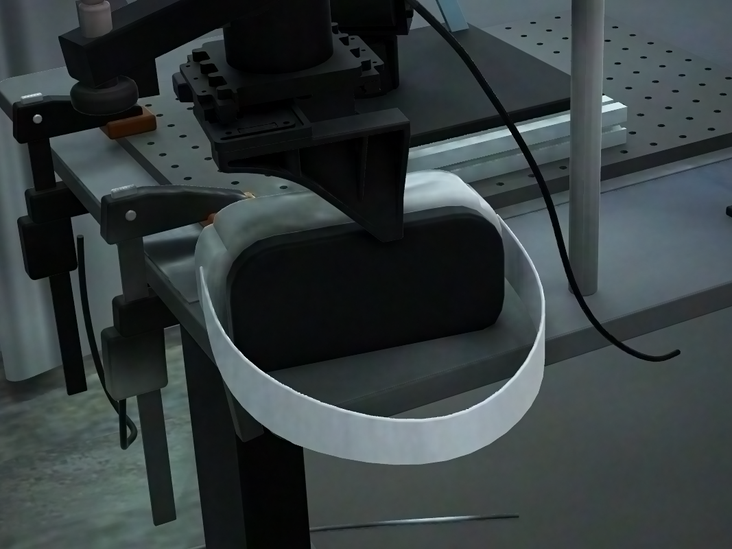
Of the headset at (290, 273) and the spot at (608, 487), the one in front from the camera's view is the headset at (290, 273).
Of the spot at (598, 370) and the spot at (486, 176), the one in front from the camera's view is the spot at (486, 176).
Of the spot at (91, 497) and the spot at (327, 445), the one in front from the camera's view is the spot at (327, 445).
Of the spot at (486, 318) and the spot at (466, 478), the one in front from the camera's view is the spot at (486, 318).
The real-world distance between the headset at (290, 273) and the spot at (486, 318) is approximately 12 centimeters.
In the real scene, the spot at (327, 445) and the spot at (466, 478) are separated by 172 centimeters, point to point.
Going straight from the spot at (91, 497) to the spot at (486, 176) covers 156 centimeters.
